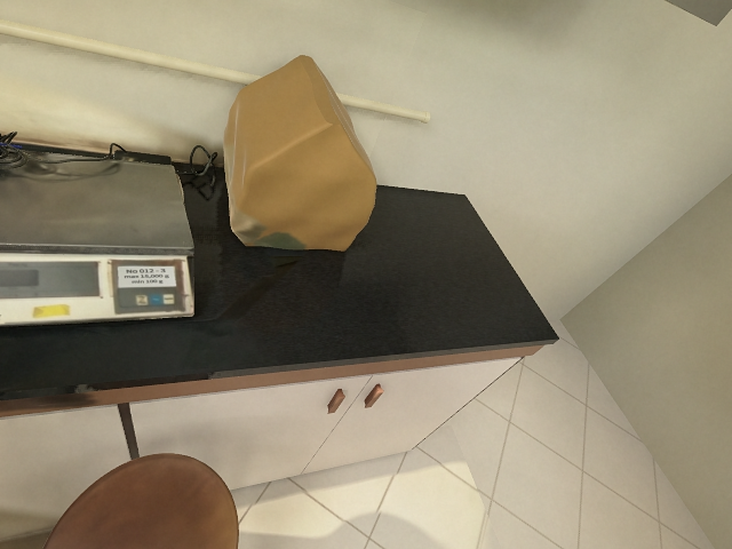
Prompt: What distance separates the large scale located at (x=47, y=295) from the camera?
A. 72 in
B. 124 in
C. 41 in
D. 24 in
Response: D

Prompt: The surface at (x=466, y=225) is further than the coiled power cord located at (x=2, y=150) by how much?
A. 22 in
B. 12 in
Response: A

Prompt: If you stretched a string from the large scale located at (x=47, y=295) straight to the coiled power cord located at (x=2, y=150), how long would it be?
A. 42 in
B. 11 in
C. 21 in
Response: B

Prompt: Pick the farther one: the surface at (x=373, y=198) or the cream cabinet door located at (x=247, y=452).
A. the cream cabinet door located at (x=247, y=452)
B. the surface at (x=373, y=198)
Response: A

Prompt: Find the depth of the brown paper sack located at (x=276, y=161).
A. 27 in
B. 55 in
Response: A

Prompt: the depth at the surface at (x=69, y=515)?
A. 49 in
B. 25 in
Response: B

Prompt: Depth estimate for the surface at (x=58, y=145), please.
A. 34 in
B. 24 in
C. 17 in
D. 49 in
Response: A

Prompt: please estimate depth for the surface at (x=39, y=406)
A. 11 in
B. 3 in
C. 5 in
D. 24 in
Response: D

